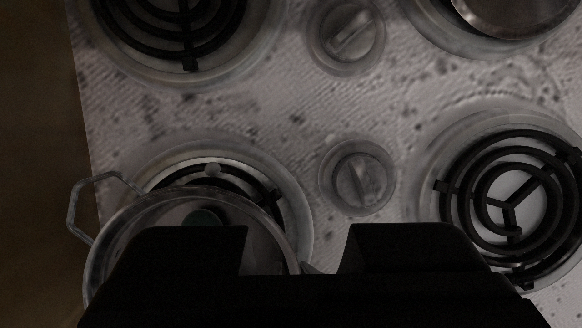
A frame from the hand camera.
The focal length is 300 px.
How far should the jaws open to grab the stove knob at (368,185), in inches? I'd put it at 1.4 inches.
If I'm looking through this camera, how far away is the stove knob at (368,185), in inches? Approximately 7.5 inches.
